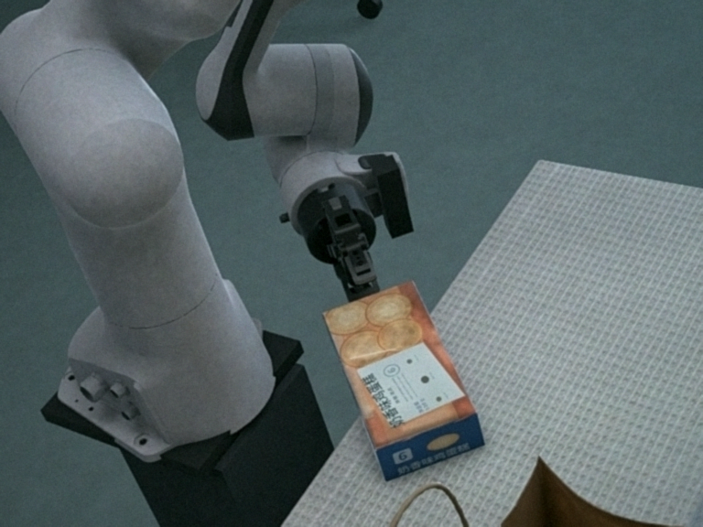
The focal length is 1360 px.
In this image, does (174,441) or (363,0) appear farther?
(363,0)

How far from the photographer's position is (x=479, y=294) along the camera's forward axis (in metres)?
1.337

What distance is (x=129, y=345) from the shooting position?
47.57 inches

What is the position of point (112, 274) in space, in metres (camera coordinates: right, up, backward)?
(-0.200, -0.010, -1.142)

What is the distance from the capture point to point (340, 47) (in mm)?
1440

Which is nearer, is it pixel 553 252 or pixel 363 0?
pixel 553 252

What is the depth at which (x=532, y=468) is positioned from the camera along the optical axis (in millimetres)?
1163

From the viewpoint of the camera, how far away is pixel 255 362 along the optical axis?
127.5 cm

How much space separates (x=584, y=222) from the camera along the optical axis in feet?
4.526

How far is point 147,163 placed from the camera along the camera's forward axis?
1.003 m

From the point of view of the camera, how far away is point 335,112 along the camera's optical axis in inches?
56.05

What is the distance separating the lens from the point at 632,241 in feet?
4.405

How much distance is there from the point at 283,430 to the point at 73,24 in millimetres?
452

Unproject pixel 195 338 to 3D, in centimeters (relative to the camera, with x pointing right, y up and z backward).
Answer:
(-13.8, -6.6, -120.3)

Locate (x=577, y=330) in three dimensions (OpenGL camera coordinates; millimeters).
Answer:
(210, -63, -1271)

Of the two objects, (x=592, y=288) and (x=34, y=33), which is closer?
(x=34, y=33)

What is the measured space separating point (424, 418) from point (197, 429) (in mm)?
219

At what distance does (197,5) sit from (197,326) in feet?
0.987

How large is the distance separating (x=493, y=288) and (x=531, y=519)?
0.537 meters

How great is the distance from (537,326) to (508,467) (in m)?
0.169

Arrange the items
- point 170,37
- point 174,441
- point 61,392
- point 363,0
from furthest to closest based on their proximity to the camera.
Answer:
point 363,0
point 61,392
point 174,441
point 170,37

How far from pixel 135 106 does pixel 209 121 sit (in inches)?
15.80

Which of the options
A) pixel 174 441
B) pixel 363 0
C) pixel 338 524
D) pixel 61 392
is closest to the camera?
pixel 338 524
